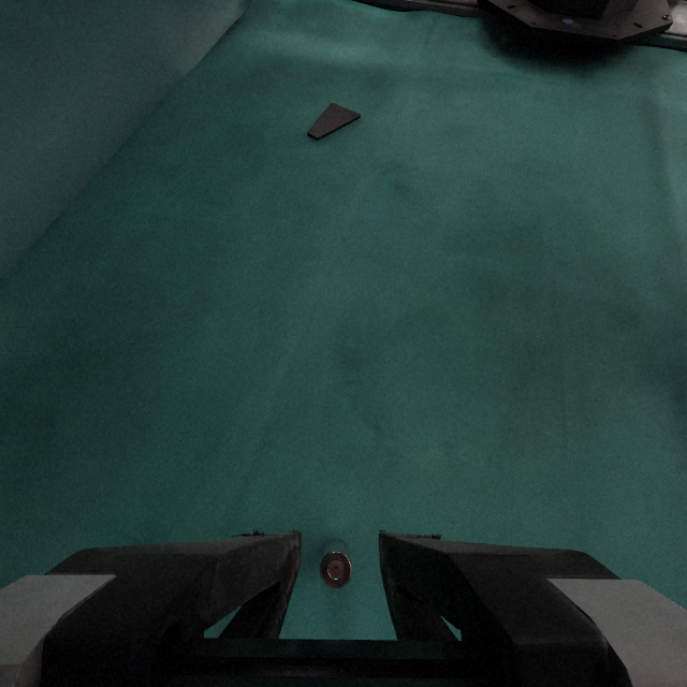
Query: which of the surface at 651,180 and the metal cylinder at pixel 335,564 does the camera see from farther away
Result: The surface at 651,180.
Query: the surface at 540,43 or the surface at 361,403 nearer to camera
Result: The surface at 361,403.
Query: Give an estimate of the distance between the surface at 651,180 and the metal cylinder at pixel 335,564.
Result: Approximately 387 millimeters.
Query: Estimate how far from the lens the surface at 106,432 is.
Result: Approximately 194 millimeters.
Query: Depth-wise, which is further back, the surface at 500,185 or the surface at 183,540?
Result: The surface at 500,185.
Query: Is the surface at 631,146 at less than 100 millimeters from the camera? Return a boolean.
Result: False
